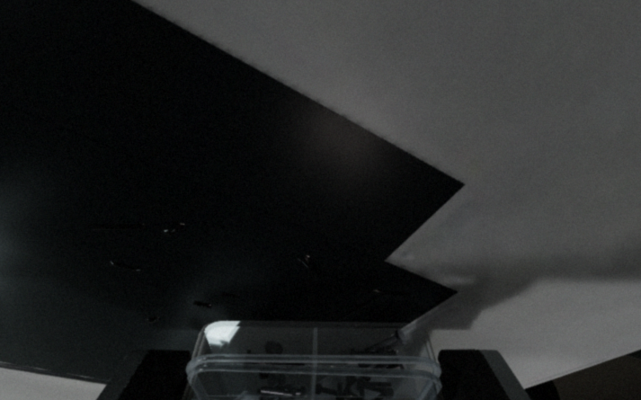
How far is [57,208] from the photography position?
59 mm

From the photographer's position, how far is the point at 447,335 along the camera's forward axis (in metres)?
0.097

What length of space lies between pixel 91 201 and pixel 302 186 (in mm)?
43

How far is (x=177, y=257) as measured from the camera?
7.0 centimetres

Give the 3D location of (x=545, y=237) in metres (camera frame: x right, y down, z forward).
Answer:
(0.050, 0.008, 0.066)

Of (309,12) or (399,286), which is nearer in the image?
(309,12)

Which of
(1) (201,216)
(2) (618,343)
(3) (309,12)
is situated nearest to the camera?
(3) (309,12)

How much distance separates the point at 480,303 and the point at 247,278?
0.215ft

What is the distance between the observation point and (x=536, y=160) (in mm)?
53

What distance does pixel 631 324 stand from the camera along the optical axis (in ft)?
0.301

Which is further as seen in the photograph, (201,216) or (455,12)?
(201,216)

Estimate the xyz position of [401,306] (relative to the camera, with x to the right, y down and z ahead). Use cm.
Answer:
(2.3, 3.0, 8.4)

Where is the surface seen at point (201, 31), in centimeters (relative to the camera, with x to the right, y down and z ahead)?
(-1.7, -2.3, 3.9)

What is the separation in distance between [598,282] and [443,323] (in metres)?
0.041

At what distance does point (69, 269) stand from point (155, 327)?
0.032 metres

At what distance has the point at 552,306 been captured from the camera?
0.279 feet

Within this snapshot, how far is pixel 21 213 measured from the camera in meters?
0.060

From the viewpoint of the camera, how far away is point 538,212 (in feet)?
0.201

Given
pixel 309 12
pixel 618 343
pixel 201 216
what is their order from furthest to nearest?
1. pixel 618 343
2. pixel 201 216
3. pixel 309 12

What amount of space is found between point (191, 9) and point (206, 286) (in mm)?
64

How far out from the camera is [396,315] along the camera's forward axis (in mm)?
87

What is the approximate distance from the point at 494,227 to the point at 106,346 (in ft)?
0.415

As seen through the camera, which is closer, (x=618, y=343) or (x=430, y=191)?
(x=430, y=191)
